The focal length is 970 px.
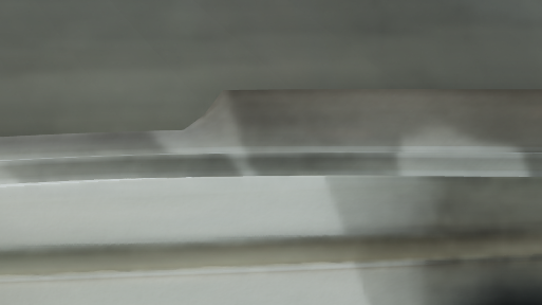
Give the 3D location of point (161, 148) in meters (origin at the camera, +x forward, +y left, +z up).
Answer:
(0.115, 0.013, 0.000)

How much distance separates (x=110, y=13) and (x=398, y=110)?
9.0cm

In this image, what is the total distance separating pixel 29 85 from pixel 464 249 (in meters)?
0.089

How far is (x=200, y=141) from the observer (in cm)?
11.4

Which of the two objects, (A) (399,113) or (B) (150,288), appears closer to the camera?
(A) (399,113)

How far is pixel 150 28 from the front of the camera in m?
0.185

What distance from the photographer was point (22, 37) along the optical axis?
0.188 m

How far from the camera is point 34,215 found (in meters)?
0.169

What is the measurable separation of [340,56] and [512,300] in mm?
55

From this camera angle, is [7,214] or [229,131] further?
[7,214]

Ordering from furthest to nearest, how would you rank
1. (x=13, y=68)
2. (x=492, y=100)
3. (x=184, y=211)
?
(x=13, y=68) > (x=184, y=211) > (x=492, y=100)

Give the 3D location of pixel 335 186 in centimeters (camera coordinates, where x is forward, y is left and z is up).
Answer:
(16.3, -1.1, -0.6)

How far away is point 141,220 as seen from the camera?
16.9 centimetres

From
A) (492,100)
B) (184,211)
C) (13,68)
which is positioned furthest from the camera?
(13,68)

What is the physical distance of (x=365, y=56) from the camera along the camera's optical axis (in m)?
0.183

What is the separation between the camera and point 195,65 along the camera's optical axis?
18.6 cm

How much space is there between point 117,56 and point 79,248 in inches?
1.52

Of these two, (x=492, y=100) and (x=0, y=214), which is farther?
(x=0, y=214)

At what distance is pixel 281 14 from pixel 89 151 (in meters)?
0.075

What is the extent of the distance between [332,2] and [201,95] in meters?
0.031

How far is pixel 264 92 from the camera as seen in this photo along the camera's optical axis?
0.368 ft

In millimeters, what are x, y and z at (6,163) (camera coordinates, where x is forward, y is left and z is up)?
(123, 33, -1)

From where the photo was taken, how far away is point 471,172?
118 millimetres
